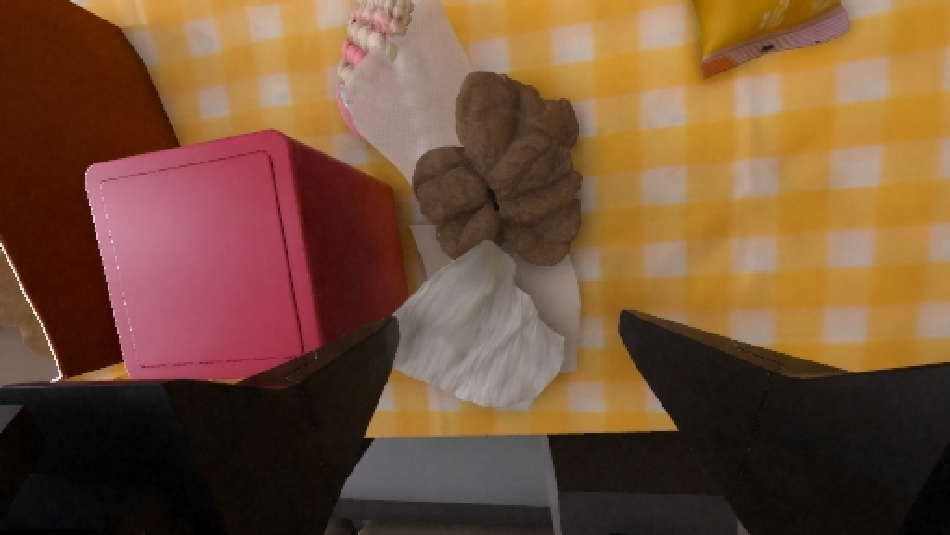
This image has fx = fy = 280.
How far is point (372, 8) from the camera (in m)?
0.167
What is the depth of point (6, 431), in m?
0.029
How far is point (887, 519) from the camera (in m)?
0.041
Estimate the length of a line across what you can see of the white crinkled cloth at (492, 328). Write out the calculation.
Actual size ≈ 9.6 cm
Opposite edges: (434, 384), (528, 295)
Apparent size = √((528 − 434)² + (384 − 295)²) = 129 px
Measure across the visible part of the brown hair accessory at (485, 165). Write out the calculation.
Actual size ≈ 10.7 cm
Opposite edges: (417, 161), (576, 172)
Apparent size = √((576 − 417)² + (172 − 161)²) = 159 px
